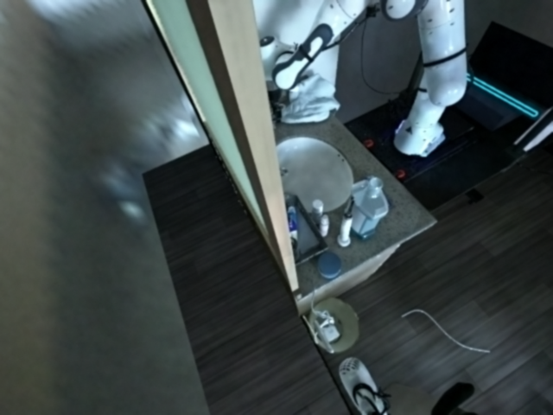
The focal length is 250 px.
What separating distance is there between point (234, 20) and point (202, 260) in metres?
1.89

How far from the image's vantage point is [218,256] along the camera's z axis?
186.9cm

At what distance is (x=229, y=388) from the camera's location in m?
1.46

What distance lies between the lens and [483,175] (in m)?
1.07

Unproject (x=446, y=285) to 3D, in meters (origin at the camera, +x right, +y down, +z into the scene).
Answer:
(1.105, 0.509, 1.604)

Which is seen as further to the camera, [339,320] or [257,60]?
[339,320]

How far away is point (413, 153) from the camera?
3.597 feet

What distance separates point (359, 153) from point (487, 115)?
675 millimetres

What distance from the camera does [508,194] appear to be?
185.7 centimetres

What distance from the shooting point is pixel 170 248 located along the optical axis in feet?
6.37

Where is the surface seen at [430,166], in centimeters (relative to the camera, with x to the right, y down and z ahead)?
(68.8, -18.3, 110.0)

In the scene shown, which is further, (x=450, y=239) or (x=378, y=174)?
(x=450, y=239)

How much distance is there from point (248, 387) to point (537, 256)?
2.04m

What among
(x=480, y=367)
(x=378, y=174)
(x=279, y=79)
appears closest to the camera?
(x=279, y=79)

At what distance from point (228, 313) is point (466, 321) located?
1486mm

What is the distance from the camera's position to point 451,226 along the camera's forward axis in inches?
70.32

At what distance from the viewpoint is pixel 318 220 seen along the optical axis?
0.89 meters
